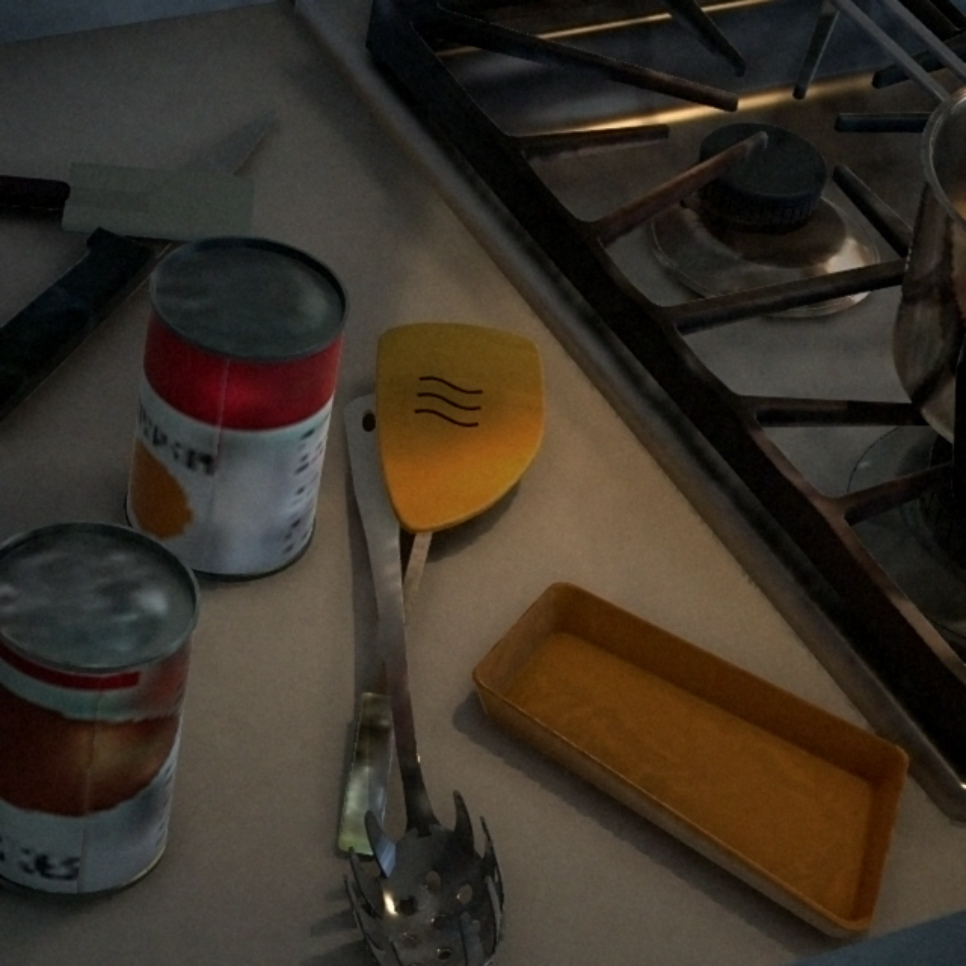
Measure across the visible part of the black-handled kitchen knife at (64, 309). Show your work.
Real size: about 2.7 cm
Edge pixels: (44, 289), (90, 335)
Size in pixels = sqrt((90 - 44)^2 + (335 - 289)^2) = 65 px
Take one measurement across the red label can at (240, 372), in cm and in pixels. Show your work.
Real size: about 13.4 cm
Edge pixels: (216, 580), (256, 237)
Size in pixels = sqrt((256 - 216)^2 + (580 - 237)^2) = 345 px
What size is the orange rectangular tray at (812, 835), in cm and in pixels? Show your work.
Real size: about 17.1 cm
Edge pixels: (517, 619), (887, 856)
Size in pixels = sqrt((887 - 517)^2 + (856 - 619)^2) = 439 px
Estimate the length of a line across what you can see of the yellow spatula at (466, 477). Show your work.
Real size: about 5.6 cm
Edge pixels: (383, 477), (520, 477)
Size in pixels = 520 - 383 = 137 px
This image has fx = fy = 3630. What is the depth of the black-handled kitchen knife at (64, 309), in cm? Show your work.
Distance from the camera = focal length * real size / size in pixels = 3630 * 2.7 / 65 = 150.8 cm
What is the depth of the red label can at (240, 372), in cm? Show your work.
Distance from the camera = focal length * real size / size in pixels = 3630 * 13.4 / 345 = 141.0 cm
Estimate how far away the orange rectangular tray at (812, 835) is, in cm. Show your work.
Distance from the camera = focal length * real size / size in pixels = 3630 * 17.1 / 439 = 141.4 cm
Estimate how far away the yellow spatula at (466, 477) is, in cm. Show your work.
Distance from the camera = focal length * real size / size in pixels = 3630 * 5.6 / 137 = 148.4 cm
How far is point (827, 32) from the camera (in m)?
1.713
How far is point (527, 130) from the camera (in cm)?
173.4
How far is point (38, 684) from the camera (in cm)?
120.7
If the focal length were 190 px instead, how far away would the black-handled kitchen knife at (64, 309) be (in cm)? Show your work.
Distance from the camera = focal length * real size / size in pixels = 190 * 2.7 / 65 = 7.9 cm
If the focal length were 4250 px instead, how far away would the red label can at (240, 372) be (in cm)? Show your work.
Distance from the camera = focal length * real size / size in pixels = 4250 * 13.4 / 345 = 165.1 cm
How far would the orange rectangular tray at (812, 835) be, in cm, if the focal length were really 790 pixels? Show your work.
Distance from the camera = focal length * real size / size in pixels = 790 * 17.1 / 439 = 30.8 cm
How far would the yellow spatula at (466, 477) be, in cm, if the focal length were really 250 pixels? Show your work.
Distance from the camera = focal length * real size / size in pixels = 250 * 5.6 / 137 = 10.2 cm
